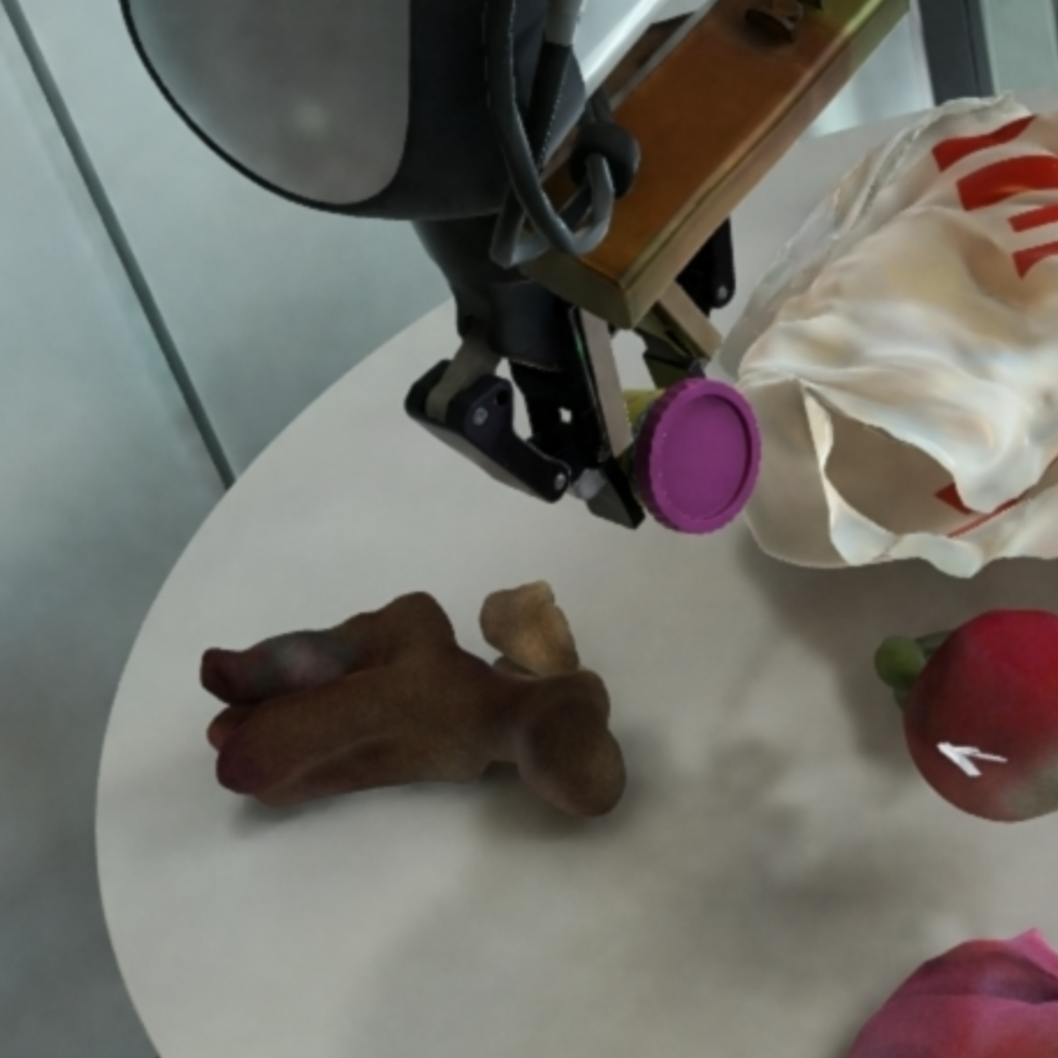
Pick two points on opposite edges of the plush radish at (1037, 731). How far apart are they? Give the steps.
Physical span ≈ 7.6 cm
Edge pixels: (1031, 818), (1047, 612)
Apparent span = √((1047 - 1031)² + (818 - 612)²) = 207 px
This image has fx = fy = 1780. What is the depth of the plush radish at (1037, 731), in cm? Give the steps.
Distance = focal length · physical span / apparent span = 1780 · 7.6 / 207 = 65.4 cm
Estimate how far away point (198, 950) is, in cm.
75.1
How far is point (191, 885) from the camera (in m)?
0.79
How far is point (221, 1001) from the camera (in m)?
0.72
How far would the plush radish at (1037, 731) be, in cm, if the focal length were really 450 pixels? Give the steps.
Distance = focal length · physical span / apparent span = 450 · 7.6 / 207 = 16.5 cm
